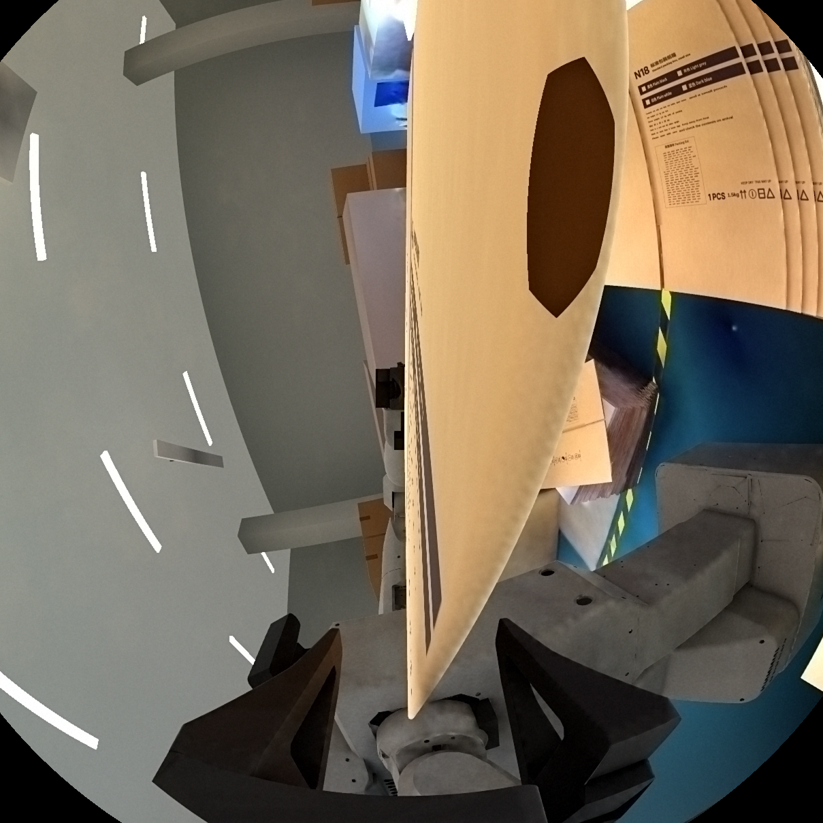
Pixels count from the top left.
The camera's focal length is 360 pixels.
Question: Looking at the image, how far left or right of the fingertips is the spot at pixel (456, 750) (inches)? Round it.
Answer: 2 inches to the right

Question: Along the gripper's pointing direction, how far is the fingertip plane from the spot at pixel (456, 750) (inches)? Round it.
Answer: 5 inches

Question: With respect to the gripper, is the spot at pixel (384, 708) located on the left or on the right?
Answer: left

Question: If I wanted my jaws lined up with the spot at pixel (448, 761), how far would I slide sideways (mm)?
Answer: 45 millimeters to the right

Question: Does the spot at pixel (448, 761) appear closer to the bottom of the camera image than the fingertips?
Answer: yes

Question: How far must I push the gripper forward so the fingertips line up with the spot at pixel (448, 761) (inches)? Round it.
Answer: 4 inches

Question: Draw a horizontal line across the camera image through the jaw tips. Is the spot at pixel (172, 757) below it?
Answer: yes

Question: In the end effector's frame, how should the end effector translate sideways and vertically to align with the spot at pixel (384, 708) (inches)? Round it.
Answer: 1 inch to the left, then 14 inches down

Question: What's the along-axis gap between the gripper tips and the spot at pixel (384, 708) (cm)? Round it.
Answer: 19 centimeters

